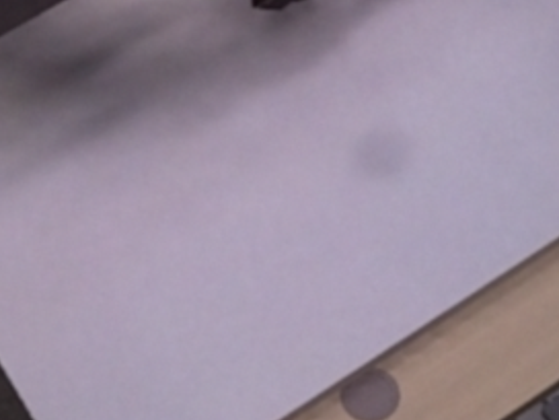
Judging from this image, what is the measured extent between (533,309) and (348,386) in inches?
6.77

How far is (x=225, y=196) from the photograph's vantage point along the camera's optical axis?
1328 millimetres

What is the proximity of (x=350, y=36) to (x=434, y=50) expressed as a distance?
82 millimetres

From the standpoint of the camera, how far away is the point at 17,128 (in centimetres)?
138.6

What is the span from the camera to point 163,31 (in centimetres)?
143.0

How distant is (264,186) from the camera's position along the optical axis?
1330 millimetres

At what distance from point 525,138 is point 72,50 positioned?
1.465 ft

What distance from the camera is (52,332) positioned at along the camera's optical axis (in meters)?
1.272

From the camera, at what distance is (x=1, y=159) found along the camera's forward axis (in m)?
1.369

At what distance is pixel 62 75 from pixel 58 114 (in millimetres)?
46

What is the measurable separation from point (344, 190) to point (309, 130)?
0.073 meters

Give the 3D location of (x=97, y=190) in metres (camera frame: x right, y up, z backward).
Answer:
(-0.169, 0.018, -1.343)

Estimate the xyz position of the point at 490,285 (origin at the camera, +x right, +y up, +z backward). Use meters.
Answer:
(0.180, -0.063, -1.269)

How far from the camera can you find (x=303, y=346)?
4.090 ft

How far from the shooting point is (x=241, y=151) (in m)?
1.351

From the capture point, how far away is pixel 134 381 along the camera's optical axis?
1.243 meters

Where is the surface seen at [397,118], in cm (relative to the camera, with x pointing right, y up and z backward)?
(10.9, 8.5, -135.5)
